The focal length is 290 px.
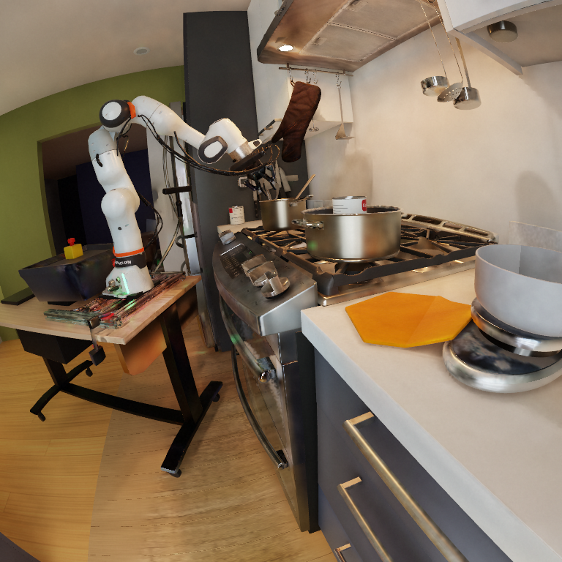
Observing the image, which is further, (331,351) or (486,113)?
(486,113)

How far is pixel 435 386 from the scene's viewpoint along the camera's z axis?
237mm

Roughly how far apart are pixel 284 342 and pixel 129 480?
1164 millimetres

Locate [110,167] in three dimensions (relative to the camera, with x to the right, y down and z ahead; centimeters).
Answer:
(-59.1, -39.2, 81.8)

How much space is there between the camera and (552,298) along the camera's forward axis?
0.17 meters

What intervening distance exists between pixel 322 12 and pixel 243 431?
1732mm

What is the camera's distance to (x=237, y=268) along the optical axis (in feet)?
2.34

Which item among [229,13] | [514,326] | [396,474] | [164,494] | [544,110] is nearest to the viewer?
[514,326]

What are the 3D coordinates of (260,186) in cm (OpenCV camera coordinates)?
(-8.2, -37.3, 108.2)

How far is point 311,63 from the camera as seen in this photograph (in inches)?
38.88

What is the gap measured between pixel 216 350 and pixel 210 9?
252.1cm

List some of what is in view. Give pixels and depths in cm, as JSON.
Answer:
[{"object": "oven door", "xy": [281, 385], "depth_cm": 50.6}, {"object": "steel pot", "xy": [383, 233], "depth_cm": 50.1}, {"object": "drawer", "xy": [343, 470], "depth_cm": 43.2}, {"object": "range knob", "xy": [282, 285], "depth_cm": 45.8}, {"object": "orange trivet", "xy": [424, 320], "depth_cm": 35.0}]

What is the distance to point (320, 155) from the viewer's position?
162.4cm

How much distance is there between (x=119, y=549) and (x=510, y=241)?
1656 mm

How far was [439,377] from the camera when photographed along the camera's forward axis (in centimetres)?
24.8

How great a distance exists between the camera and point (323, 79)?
110.3cm

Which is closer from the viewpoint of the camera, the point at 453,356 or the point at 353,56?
the point at 453,356

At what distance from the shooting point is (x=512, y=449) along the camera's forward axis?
14.2 cm
